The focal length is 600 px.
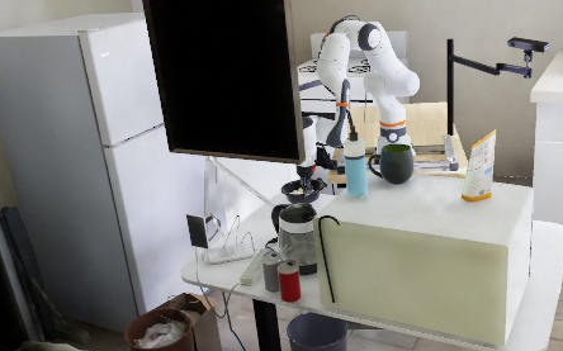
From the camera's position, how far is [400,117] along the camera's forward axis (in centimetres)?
255.3

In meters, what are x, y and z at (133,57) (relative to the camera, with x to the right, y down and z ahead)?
(-0.648, -0.518, 2.639)

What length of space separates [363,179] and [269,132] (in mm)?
322

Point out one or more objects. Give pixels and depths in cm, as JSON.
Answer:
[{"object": "dark mug", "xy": [392, 172], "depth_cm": 181.2}, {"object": "white power strip", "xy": [254, 273], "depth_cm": 199.3}, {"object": "large box", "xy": [427, 278], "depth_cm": 158.1}, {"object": "desk lamp", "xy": [211, 256], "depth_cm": 216.6}, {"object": "red soda can", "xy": [289, 283], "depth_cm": 182.4}, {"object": "bin", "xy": [311, 350], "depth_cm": 231.0}]

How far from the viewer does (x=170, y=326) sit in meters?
2.594

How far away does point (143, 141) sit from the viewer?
9.016 ft

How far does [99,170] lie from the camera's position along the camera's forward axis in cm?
268.3

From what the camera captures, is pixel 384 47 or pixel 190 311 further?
pixel 190 311

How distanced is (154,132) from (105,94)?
1.127 ft

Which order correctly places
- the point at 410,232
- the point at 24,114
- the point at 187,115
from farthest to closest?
the point at 24,114
the point at 187,115
the point at 410,232

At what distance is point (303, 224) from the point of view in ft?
6.364

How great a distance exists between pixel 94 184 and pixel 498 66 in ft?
5.979

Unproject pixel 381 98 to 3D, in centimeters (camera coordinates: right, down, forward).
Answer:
(42.5, -33.0, 255.0)

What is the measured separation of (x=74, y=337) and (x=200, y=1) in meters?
2.096

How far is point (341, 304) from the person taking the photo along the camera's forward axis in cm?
176.4

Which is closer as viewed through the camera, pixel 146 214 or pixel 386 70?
pixel 386 70

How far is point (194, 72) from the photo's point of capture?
1.699m

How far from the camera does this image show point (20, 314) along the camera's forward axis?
8.771ft
